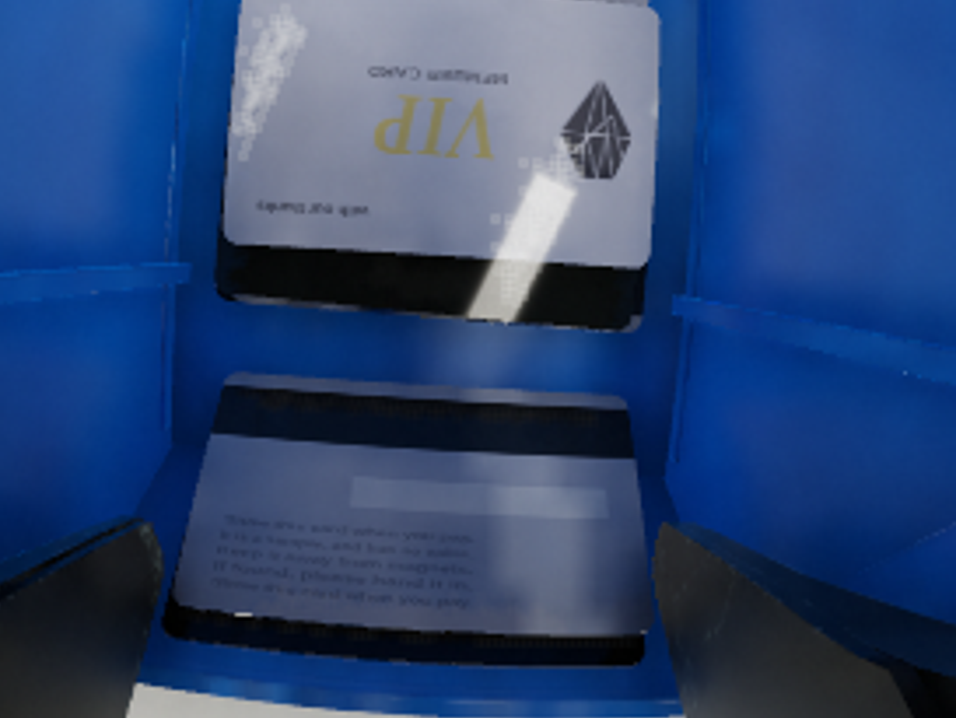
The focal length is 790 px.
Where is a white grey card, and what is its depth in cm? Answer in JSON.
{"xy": [460, 481], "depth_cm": 14.8}
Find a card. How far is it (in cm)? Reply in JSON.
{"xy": [330, 64], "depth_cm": 15.0}
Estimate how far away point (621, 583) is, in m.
0.134
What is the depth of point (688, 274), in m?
0.163
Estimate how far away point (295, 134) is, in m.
0.151
